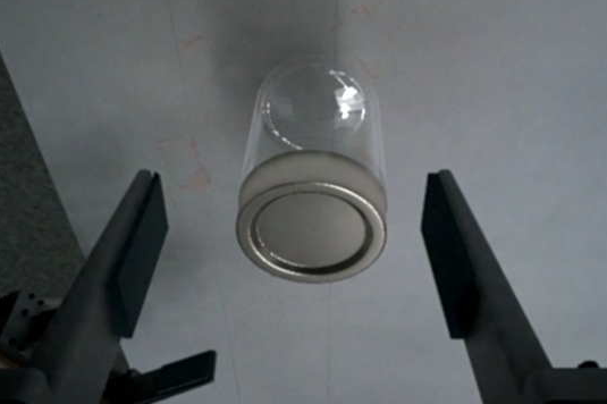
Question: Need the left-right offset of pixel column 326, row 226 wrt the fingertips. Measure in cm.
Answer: For pixel column 326, row 226: 1.3 cm right.

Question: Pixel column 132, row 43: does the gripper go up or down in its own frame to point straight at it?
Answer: In gripper coordinates, the vertical direction toward pixel column 132, row 43 is down.

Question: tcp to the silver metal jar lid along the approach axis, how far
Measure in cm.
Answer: 6.8 cm from the fingertips.

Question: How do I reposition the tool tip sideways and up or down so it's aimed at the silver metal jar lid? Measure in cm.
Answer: 0.1 cm right and 6.8 cm down should do it.

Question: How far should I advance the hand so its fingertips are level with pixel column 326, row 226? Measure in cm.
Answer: Around 6.7 cm to go.

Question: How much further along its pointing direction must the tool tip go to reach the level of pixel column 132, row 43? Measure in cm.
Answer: Around 16.9 cm forward.

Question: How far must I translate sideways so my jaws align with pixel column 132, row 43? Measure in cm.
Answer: Close to 9.8 cm left.

